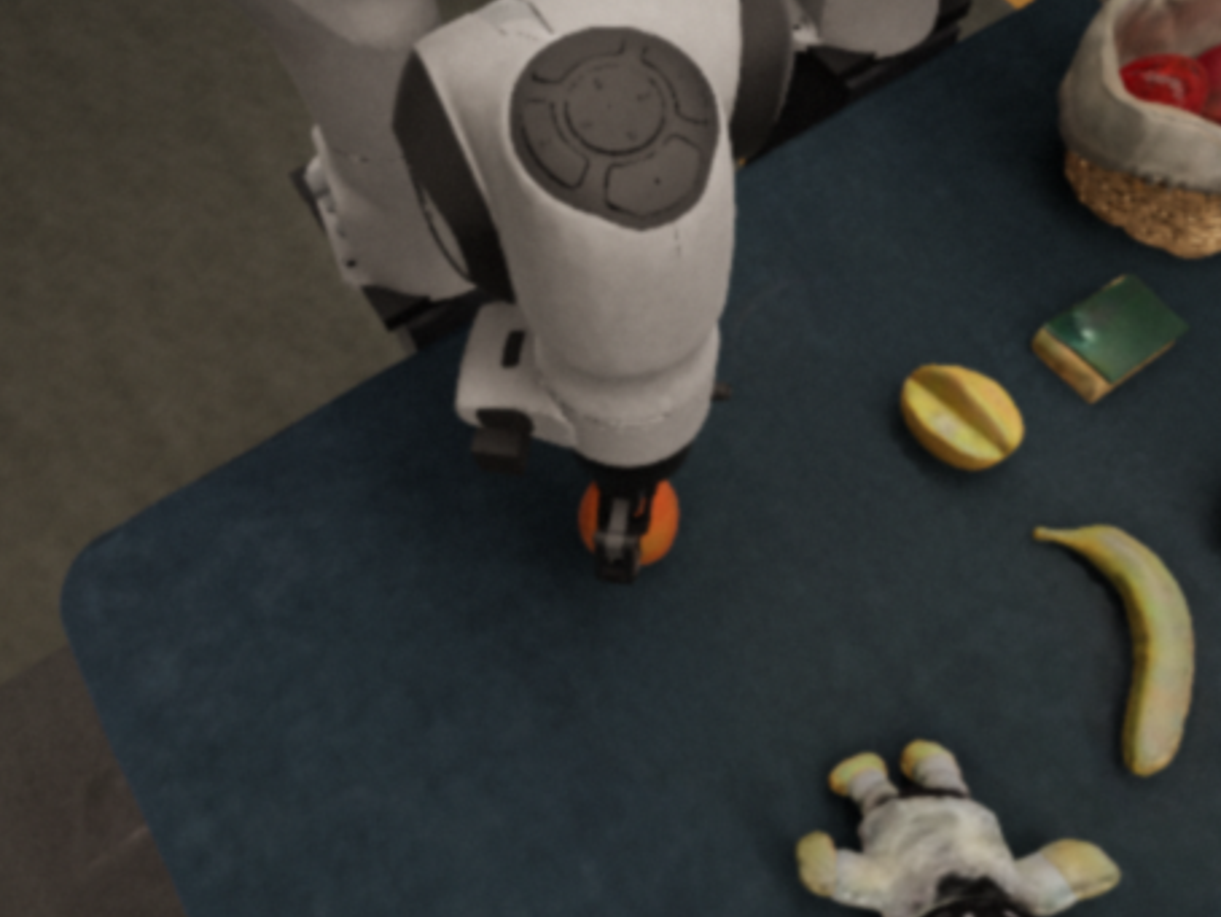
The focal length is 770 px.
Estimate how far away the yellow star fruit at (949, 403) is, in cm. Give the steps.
True span ≈ 9.3 cm
Endpoints: (917, 371), (1003, 457)
Apparent span = √((1003 − 917)² + (457 − 371)²) = 122 px
Distance = focal length × true span ÷ apparent span = 770 × 9.3 ÷ 122 = 58.7 cm
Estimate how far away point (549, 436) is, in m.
0.395
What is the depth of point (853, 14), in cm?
72.8
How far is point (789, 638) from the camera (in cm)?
58.7
